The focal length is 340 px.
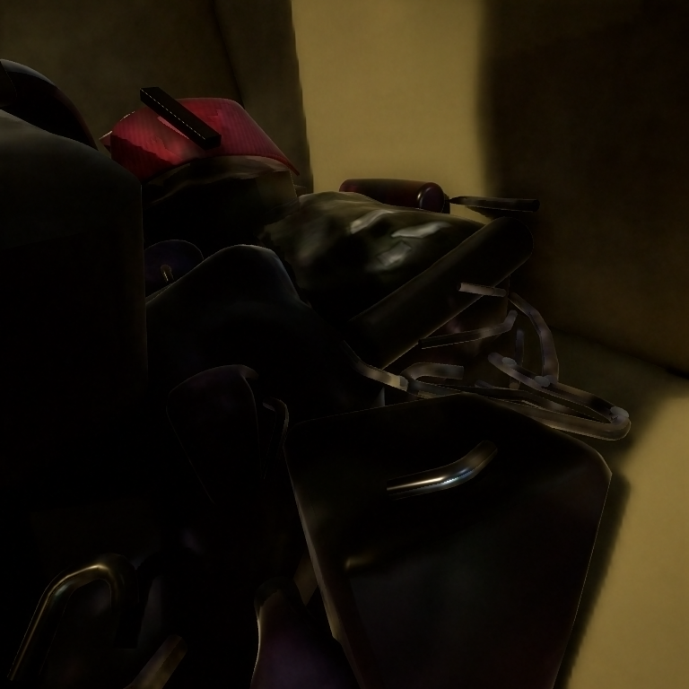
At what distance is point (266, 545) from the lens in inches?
2.04

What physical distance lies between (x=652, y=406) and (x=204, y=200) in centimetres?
14.3

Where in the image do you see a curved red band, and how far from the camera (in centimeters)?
[161,133], 10.1 centimeters

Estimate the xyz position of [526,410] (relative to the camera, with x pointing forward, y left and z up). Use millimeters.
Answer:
(56, -29, -11)

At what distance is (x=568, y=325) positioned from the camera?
0.104m

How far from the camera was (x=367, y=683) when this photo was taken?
0.030 m

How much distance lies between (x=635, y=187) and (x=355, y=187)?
0.108 metres

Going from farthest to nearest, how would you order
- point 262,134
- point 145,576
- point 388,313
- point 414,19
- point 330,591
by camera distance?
1. point 262,134
2. point 414,19
3. point 388,313
4. point 145,576
5. point 330,591

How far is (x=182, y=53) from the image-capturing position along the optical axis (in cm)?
22.2

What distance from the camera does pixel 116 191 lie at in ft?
0.102

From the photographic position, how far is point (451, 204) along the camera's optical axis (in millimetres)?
123

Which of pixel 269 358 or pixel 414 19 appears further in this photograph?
pixel 414 19

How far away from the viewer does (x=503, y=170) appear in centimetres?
10.0

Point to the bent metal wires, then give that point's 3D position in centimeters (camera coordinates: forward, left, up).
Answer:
[588, 423], at (5.4, -3.8, -1.2)

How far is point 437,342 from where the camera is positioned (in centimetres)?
7.5

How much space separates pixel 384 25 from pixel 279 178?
6.4 cm

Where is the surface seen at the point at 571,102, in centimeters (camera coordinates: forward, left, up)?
(7.9, -5.2, 5.5)

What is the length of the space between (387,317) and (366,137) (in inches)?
4.27

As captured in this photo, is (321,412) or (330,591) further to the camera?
(321,412)
